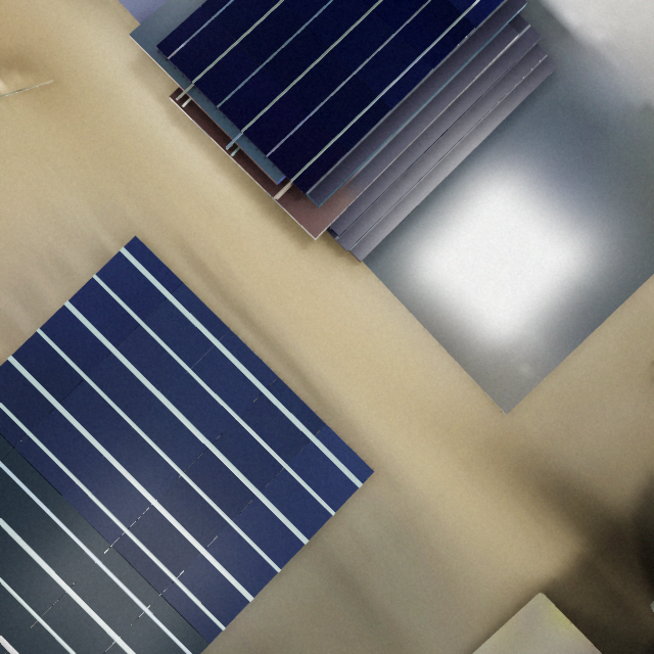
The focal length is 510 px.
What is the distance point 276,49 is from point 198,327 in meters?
0.152

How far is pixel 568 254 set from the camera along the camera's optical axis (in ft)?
0.952

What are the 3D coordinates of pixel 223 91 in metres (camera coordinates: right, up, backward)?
(-0.053, 0.121, -0.264)

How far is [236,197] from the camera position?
28.8cm

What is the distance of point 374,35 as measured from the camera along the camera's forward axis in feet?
0.883

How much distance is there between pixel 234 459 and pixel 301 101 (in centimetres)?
19.2

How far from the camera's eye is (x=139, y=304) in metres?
0.281

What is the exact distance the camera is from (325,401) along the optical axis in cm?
28.3

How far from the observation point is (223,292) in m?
0.285

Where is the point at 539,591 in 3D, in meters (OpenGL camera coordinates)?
(0.116, -0.145, -0.281)

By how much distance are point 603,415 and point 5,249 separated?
344 millimetres

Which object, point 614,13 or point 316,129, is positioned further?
point 614,13

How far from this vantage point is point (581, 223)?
29.2 centimetres

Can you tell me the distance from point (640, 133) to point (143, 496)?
0.345 meters

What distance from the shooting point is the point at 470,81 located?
0.278 meters

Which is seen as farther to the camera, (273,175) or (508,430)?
(508,430)

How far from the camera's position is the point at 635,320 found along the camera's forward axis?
0.955 feet

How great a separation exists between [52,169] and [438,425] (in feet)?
0.846

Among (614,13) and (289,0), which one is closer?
(289,0)

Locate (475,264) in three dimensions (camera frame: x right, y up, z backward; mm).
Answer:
(84, 35, -288)

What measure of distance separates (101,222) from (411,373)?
19.1cm
